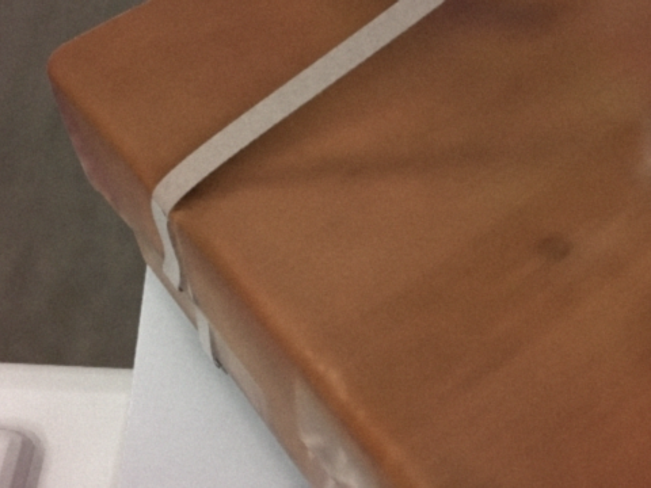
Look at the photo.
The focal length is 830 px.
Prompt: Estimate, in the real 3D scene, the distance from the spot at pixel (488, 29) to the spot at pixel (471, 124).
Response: ~5.2 centimetres

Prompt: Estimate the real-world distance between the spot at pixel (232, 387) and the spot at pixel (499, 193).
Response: ~18.6 centimetres

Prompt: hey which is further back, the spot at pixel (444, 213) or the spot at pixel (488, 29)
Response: The spot at pixel (488, 29)

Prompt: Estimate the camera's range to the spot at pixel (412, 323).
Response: ~26.8 centimetres

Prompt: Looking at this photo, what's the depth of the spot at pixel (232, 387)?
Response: ~42.2 centimetres

